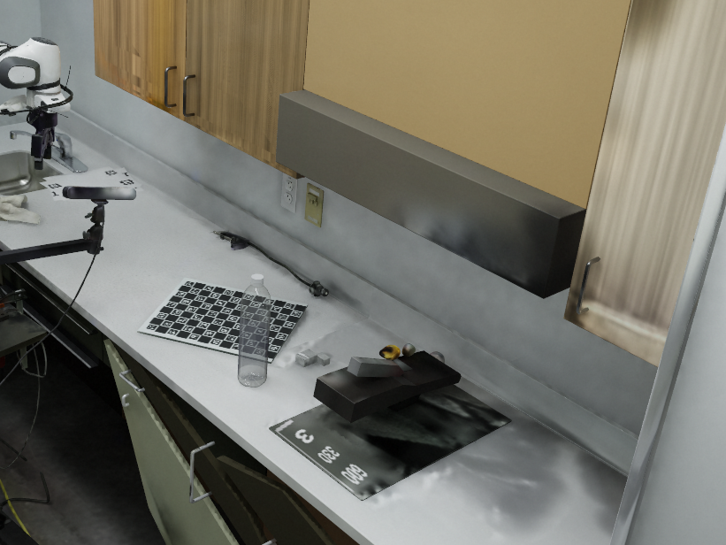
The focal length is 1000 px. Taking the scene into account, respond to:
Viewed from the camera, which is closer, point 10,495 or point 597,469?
point 597,469

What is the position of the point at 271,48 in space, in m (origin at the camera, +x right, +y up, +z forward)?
(-0.212, 0.516, 2.307)

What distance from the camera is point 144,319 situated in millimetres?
2690

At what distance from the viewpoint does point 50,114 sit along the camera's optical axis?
268.4cm

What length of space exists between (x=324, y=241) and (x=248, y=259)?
29.6cm

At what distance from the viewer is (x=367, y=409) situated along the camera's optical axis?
7.419ft

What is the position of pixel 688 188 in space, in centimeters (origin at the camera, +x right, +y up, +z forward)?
(52.2, 13.4, 161.9)

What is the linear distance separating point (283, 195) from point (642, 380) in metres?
1.239

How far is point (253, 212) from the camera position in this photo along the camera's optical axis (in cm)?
312.4

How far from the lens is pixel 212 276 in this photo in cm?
294.8

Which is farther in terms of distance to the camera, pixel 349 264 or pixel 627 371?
pixel 349 264

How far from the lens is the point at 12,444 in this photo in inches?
138.72

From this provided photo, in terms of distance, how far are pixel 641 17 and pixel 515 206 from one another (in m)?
0.387

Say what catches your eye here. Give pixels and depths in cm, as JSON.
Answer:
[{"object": "checkerboard calibration board", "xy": [220, 315], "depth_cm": 272.0}, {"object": "black cable", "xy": [234, 240], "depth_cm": 314.1}, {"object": "water bottle", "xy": [249, 326], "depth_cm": 236.7}, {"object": "flat black panel", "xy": [347, 458], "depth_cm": 223.5}]

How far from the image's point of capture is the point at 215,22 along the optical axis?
2.439 meters

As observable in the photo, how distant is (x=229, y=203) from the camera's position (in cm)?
318.3

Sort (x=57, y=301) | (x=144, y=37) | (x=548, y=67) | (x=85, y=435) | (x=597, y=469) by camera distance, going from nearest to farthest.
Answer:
(x=548, y=67)
(x=597, y=469)
(x=144, y=37)
(x=57, y=301)
(x=85, y=435)

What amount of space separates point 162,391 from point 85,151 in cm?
151.8
